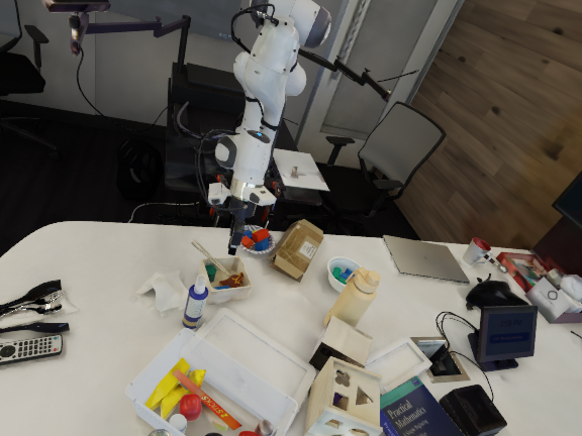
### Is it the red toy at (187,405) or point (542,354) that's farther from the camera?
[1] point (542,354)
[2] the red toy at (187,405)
1

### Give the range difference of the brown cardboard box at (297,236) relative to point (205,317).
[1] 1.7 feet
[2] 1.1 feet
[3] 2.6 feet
2

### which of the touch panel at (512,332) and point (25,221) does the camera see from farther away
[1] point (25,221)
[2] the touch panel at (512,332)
1

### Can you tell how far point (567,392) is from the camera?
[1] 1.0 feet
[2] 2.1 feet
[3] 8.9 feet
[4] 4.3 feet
4

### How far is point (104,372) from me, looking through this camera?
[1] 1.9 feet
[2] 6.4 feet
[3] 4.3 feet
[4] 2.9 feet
4

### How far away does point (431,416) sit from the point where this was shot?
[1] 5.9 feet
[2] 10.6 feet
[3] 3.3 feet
3

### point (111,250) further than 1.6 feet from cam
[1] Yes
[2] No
1

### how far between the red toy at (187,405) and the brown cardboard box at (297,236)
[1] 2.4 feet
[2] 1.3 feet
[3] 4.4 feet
1

